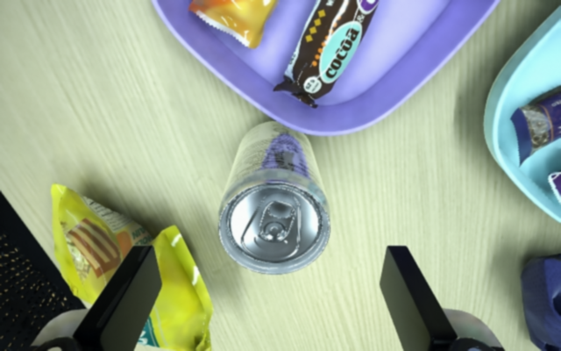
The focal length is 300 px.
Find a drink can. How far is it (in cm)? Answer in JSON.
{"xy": [279, 171], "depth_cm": 14.0}
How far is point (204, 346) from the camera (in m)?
0.263
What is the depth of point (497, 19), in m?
0.200
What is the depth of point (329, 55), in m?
0.177
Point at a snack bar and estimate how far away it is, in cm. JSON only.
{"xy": [323, 37], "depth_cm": 17.5}
